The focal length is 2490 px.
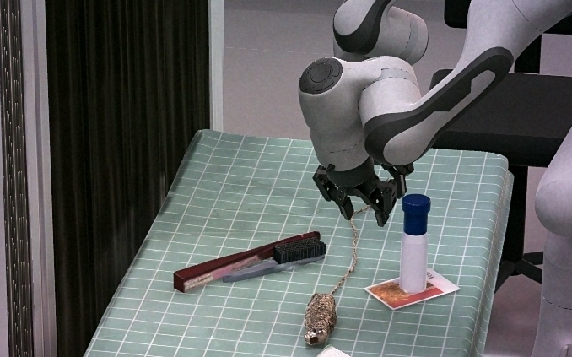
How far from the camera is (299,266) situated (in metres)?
4.318

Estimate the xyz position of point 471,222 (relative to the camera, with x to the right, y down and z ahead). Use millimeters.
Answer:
(333, 79, 4487)

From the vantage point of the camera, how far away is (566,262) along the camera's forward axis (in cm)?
382.7

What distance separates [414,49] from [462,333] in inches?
19.83

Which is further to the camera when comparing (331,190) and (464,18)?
(464,18)

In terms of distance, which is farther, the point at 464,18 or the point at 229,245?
the point at 464,18

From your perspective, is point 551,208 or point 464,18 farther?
point 464,18

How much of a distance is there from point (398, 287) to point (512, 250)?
5.055 feet

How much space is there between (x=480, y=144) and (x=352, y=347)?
59.24 inches

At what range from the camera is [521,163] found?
547.7cm

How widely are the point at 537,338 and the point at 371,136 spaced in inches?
18.85

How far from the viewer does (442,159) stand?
4.751 metres

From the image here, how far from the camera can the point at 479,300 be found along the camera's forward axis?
4.220 metres

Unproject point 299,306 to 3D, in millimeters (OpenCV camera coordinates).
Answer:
(22, 215, 4175)

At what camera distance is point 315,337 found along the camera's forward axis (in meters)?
4.050

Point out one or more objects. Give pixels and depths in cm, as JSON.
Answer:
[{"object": "long dark red bar", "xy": [205, 274], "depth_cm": 424.2}, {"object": "brush", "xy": [292, 254], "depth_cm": 430.2}]

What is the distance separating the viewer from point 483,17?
3.640 metres

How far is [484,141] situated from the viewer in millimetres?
5474
